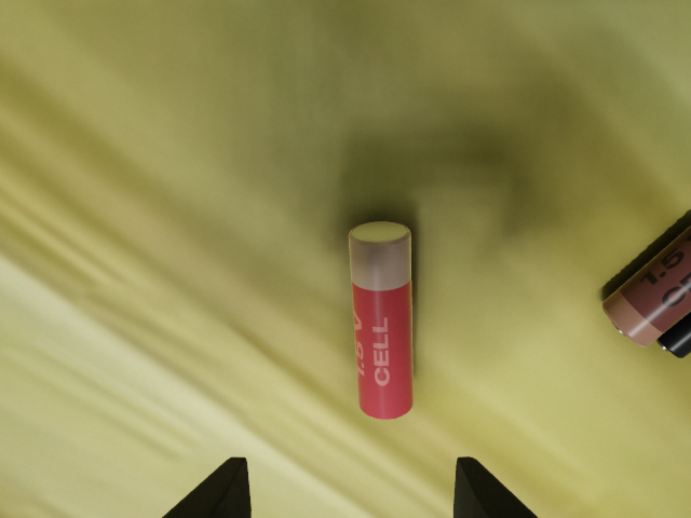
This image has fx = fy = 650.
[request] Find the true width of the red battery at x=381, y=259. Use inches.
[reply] 0.5 in
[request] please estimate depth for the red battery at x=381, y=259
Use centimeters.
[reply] 14.5 cm
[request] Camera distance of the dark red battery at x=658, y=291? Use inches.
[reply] 5.8 in
